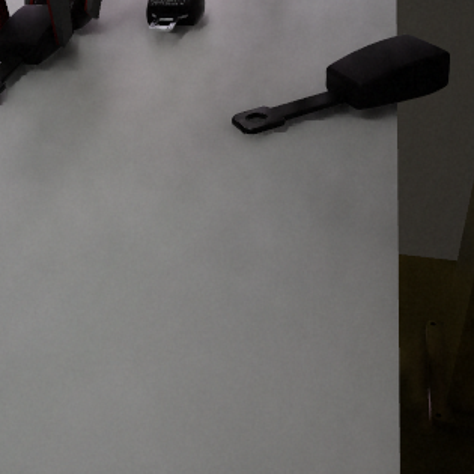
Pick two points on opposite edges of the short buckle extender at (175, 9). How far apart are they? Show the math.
True span ≈ 5.7 cm
Edges: (145, 9), (204, 9)
Span in pixels = 204 - 145 = 59 px
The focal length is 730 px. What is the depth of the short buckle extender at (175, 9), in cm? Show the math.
Depth = focal length · true span / span in pixels = 730 · 5.7 / 59 = 70.5 cm
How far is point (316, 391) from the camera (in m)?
0.30
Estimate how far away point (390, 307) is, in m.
0.34
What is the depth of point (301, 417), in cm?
28.9
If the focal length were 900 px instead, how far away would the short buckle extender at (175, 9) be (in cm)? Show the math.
Depth = focal length · true span / span in pixels = 900 · 5.7 / 59 = 86.9 cm
